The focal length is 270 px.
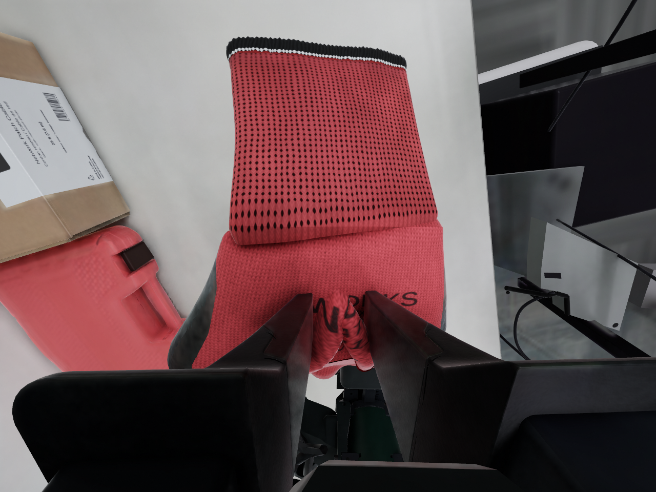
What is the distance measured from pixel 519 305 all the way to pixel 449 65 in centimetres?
145.7

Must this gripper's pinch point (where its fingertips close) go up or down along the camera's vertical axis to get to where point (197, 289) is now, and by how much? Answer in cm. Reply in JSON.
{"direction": "down", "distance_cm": 5.5}

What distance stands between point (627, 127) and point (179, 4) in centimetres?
84.8

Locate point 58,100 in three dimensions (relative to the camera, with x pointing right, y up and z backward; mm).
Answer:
(-354, 191, -355)

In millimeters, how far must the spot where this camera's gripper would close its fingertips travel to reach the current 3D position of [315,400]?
573

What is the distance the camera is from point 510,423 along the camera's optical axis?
0.040 m

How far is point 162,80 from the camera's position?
36.5cm

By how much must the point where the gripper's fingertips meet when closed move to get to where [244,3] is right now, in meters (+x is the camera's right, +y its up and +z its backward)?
(-0.109, 0.327, -0.226)

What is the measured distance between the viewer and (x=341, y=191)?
0.099 m

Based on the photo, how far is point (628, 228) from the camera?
1.277m

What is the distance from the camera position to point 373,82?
118mm

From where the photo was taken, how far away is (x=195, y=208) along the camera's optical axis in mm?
429

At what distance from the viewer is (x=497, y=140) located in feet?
2.454

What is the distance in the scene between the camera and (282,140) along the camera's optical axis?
0.326 ft

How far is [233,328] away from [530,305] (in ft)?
5.719

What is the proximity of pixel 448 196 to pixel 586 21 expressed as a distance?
117.3 cm

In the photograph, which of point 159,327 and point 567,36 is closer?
point 159,327

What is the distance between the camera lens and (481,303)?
512 mm

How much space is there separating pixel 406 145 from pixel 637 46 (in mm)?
447

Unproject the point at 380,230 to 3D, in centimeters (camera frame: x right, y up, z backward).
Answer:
(2.0, 0.6, -10.5)

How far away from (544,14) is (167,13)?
1275mm

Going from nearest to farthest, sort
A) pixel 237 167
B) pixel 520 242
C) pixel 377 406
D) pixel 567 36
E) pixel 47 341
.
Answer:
pixel 237 167, pixel 377 406, pixel 47 341, pixel 520 242, pixel 567 36

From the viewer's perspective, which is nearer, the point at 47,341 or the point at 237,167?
the point at 237,167

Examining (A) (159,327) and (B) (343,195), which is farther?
(A) (159,327)

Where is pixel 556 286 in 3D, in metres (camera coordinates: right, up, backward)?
(0.406, -0.072, -0.480)

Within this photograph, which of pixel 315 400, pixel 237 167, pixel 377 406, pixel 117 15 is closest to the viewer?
pixel 237 167

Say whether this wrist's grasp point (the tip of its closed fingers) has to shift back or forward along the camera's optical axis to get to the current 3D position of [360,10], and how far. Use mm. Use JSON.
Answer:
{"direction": "forward", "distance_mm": 232}
